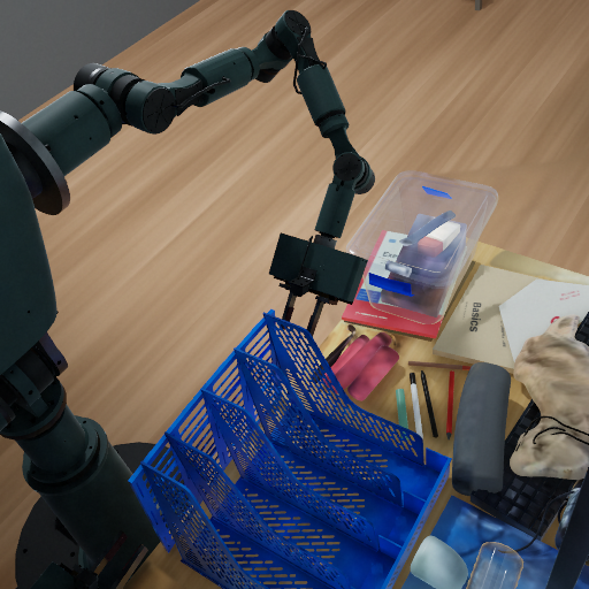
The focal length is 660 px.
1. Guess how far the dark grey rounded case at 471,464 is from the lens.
99.5 cm
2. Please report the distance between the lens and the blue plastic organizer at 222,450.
108.4 cm
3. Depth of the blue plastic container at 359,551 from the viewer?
99.8 cm
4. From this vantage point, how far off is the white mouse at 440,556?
92.0 cm
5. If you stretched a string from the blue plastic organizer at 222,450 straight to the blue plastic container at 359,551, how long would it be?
26.7 cm
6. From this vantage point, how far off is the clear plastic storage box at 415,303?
122.0 cm
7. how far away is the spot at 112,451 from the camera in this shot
126.5 cm
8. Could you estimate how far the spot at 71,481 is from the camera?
118.2 cm
